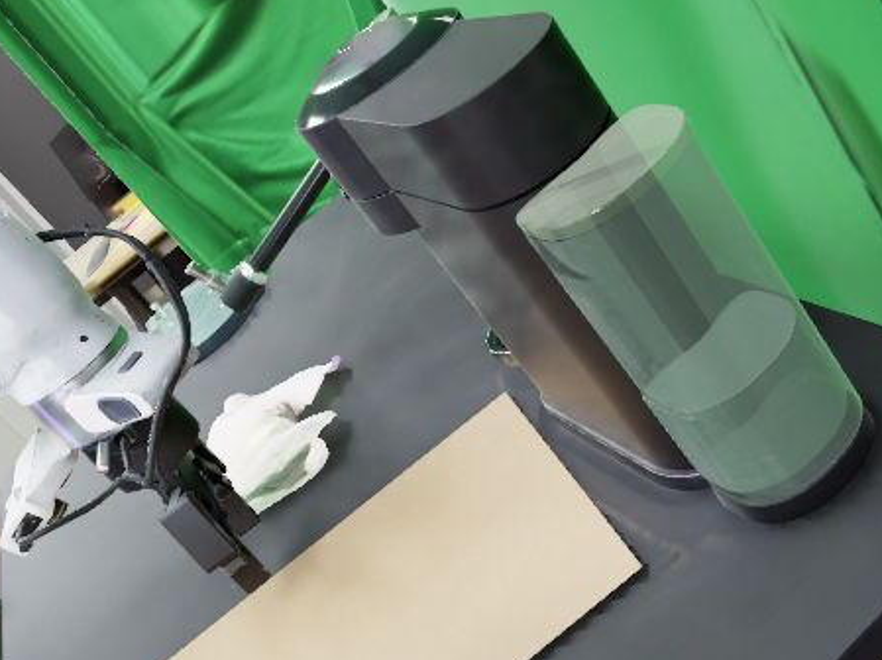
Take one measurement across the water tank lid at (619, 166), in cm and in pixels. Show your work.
Physical size: about 9.9 cm
Endpoints: (540, 239), (682, 110)
Size in the image = sqrt((682 - 540)^2 + (239 - 110)^2) = 192 px
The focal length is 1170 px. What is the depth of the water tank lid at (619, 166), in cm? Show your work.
Distance = focal length * physical size / size in the image = 1170 * 9.9 / 192 = 60.3 cm
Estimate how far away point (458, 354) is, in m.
1.088
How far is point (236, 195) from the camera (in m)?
1.875
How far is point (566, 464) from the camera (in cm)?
84.5
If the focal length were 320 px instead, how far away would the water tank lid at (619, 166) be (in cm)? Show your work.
Distance = focal length * physical size / size in the image = 320 * 9.9 / 192 = 16.5 cm
